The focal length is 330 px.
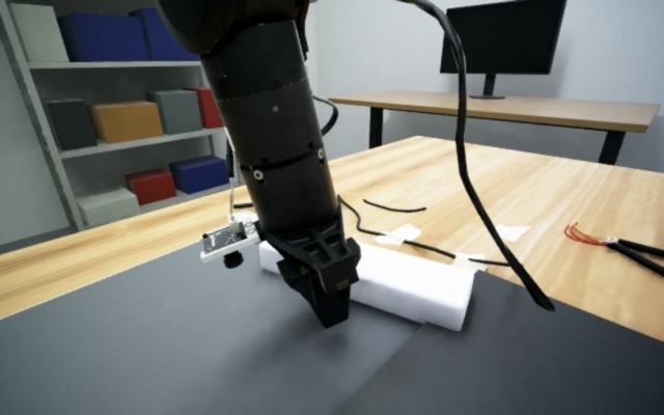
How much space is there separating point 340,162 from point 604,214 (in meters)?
0.46

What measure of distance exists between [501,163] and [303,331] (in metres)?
0.60

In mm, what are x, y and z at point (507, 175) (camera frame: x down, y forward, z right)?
(-59, 620, 329)

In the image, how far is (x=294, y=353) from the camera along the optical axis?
0.25 meters

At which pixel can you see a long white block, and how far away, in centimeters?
[427,298], 26.0 centimeters

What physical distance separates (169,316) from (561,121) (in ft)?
4.80

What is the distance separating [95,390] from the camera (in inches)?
8.72

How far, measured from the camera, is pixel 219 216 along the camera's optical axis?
0.47m

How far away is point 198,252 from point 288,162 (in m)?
0.24

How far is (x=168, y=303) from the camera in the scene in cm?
30.1

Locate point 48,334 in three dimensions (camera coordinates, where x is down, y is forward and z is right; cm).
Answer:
(10.3, 26.8, -23.0)

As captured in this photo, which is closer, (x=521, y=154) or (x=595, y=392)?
(x=595, y=392)

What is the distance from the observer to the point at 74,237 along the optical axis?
1.384ft

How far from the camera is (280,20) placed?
179 millimetres

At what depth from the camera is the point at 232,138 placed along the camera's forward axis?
0.634 ft

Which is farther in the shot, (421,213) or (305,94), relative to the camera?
(421,213)

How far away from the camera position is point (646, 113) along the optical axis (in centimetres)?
131.4

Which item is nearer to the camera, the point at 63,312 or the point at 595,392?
the point at 595,392
